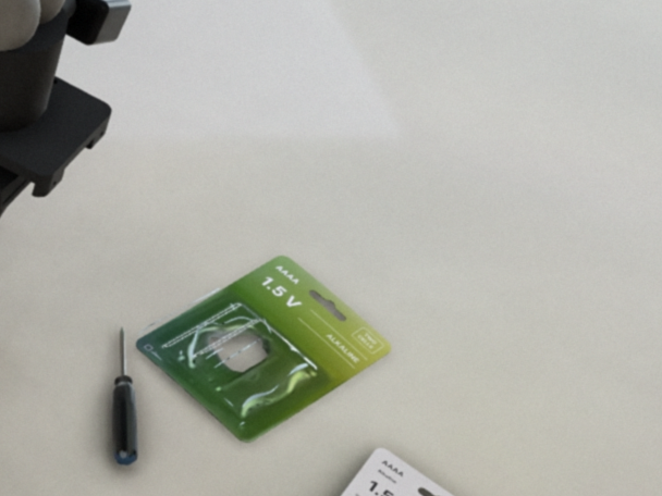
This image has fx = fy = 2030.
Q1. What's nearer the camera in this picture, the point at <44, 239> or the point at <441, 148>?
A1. the point at <44, 239>

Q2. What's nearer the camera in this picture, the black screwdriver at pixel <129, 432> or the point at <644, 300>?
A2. the black screwdriver at pixel <129, 432>

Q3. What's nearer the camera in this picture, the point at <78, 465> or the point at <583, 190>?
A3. the point at <78, 465>

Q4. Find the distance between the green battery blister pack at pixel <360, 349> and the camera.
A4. around 1.053 m

